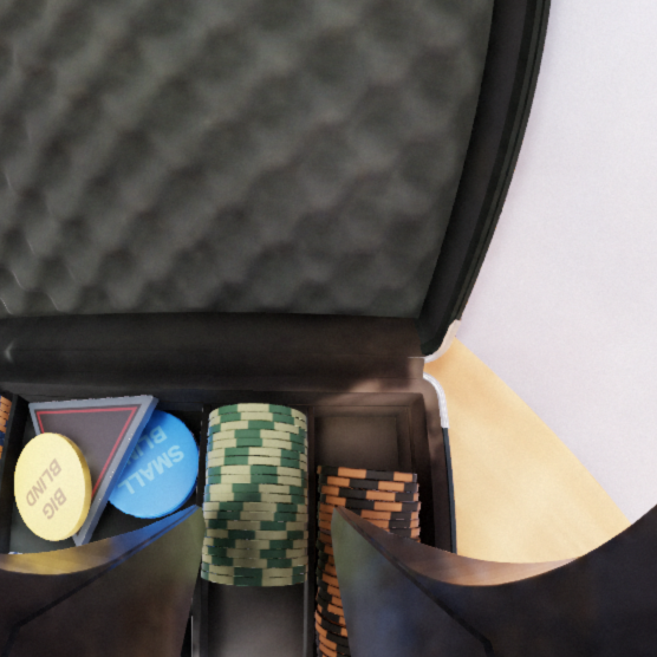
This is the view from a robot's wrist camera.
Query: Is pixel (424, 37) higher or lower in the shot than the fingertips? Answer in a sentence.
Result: Pixel (424, 37) is higher in the shot.
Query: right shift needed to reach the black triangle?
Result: no
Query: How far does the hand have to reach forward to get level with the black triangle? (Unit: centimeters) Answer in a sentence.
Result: Looking down the gripper's axis, the fingertips are behind the black triangle by 3 cm.
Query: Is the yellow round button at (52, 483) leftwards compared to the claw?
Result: yes
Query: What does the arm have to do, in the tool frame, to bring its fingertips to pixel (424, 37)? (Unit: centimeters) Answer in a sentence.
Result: Using the gripper's own axes, the move from the fingertips to pixel (424, 37) is 5 cm to the right, 15 cm up and 4 cm forward.
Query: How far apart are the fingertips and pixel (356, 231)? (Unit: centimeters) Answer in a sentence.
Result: The gap between the jaw tips and pixel (356, 231) is about 10 cm.
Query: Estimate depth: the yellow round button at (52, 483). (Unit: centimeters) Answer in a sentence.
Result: The yellow round button at (52, 483) sits 14 cm from the camera.
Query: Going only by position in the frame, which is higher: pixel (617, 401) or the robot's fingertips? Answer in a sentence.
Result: In the frame, pixel (617, 401) appears higher than the robot's fingertips.
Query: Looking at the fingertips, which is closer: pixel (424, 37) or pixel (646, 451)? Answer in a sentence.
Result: Between pixel (646, 451) and pixel (424, 37), the end-of-arm tool is nearest to pixel (424, 37).
